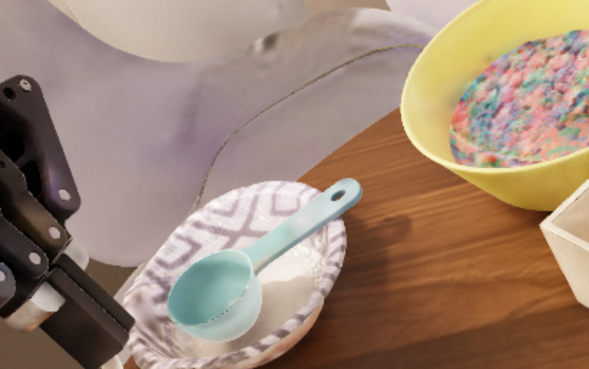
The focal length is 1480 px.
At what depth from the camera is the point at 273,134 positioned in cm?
214.6

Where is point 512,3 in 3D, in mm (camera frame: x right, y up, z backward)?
(134, 111, -914)

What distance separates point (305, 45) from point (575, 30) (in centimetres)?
138.6

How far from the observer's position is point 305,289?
0.894 meters

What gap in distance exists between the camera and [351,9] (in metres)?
2.335

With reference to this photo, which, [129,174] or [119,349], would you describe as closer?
[119,349]

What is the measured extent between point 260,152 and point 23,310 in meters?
1.624

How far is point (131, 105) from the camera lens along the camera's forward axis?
230.8 cm

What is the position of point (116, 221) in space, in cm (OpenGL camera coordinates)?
(-25.8, -5.4, -213.7)

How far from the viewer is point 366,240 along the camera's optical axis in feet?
2.967

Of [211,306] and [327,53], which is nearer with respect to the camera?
[211,306]

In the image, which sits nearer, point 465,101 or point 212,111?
point 465,101

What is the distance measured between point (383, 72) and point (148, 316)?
1.290 m

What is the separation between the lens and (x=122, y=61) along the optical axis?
239.6 centimetres

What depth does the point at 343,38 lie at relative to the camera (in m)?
2.254

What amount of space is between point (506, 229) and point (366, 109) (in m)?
1.262

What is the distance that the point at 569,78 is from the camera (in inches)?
34.70
